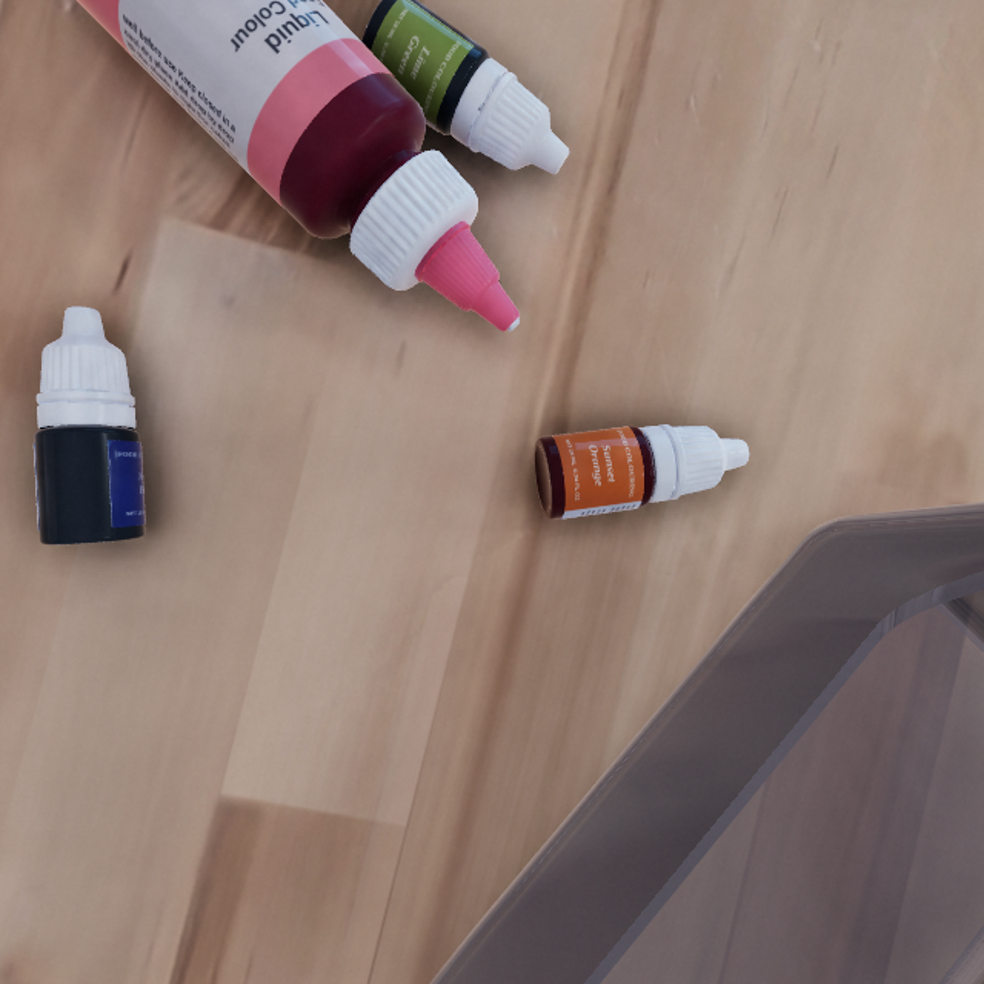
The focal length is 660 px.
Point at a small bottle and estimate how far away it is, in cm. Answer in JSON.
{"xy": [83, 509], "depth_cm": 13.2}
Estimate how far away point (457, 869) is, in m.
0.16
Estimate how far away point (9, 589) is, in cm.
14.9
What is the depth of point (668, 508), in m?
0.17
